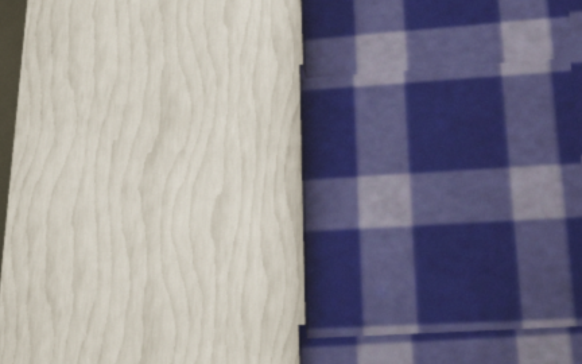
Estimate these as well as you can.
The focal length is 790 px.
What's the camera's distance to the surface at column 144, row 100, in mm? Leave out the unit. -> 237
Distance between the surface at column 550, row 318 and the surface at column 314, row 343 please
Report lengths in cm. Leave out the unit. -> 6.1
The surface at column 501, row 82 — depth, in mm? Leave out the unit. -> 214
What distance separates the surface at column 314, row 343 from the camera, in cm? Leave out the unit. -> 20.8
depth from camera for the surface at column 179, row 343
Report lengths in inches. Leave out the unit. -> 8.6
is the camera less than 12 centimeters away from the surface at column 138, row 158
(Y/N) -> N
